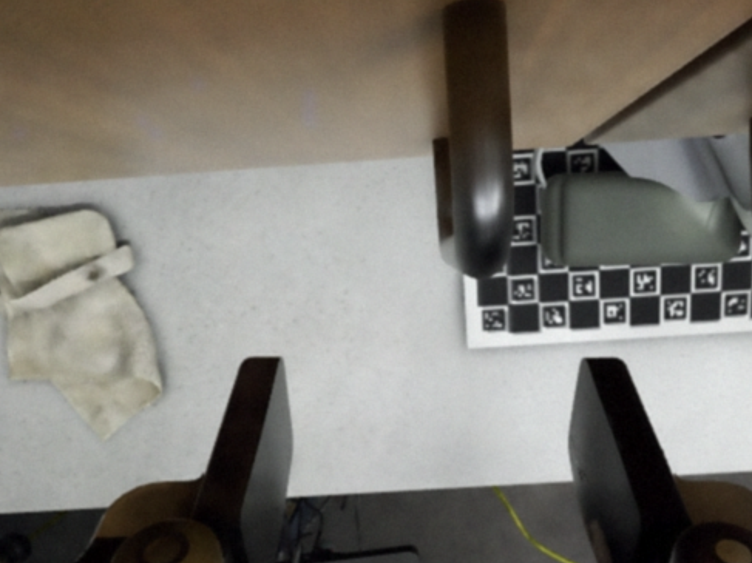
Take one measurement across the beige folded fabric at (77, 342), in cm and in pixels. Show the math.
Actual span ≈ 24.3 cm
Opposite edges: (47, 213), (100, 440)
Span in the image = √((100 - 47)² + (440 - 213)²) = 233 px
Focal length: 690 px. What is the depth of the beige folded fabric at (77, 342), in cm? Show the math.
Distance = focal length · actual span / span in the image = 690 · 24.3 / 233 = 72.0 cm
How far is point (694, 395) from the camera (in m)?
0.729
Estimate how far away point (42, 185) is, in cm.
71.6
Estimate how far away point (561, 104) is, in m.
0.150
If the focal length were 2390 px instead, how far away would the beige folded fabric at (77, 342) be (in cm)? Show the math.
Distance = focal length · actual span / span in the image = 2390 · 24.3 / 233 = 249.3 cm
